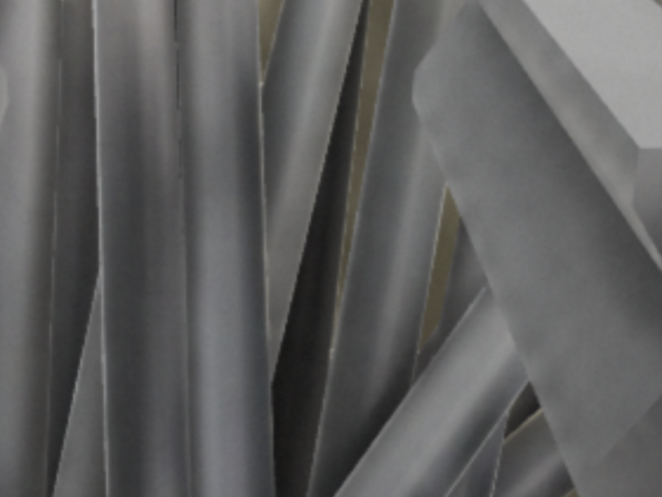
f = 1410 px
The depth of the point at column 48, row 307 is 8.0 in.
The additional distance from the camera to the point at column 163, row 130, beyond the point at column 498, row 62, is 3.1 in.
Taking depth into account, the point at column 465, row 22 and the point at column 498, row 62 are 0.5 in apart.
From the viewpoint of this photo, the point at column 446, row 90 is 4.5 in away.
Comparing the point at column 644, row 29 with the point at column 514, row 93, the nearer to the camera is the point at column 644, row 29.
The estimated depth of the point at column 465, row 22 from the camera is 4.7 in.
